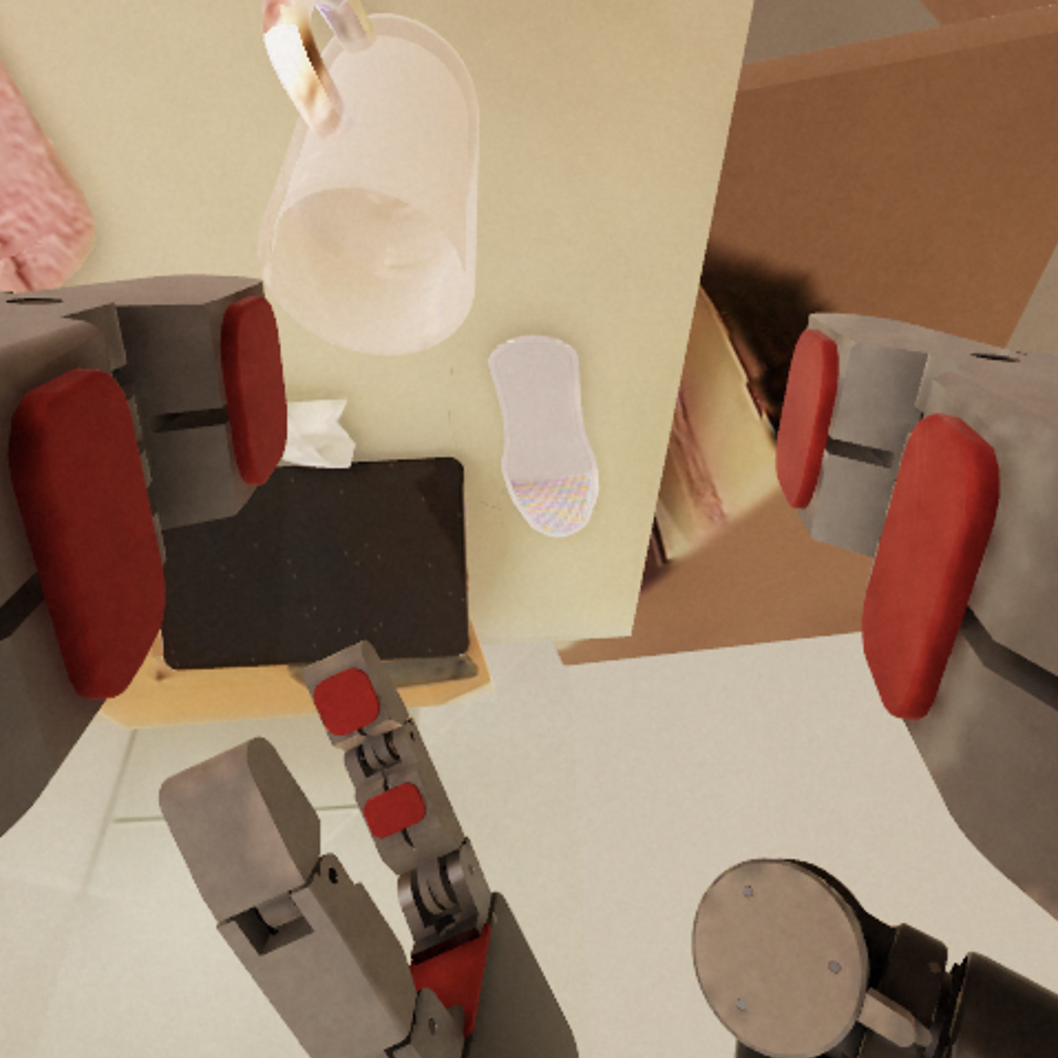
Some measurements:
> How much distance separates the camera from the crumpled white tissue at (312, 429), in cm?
Approximately 48.9 cm.
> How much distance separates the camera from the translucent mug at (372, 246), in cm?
Approximately 31.3 cm.
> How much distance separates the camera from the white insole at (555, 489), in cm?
Approximately 59.3 cm.
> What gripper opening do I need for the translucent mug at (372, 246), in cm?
Approximately 7.9 cm.
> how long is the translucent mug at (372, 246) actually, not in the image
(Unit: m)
Approximately 0.141 m.
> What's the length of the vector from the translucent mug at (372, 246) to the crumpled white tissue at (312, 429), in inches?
Approximately 8.3 in.
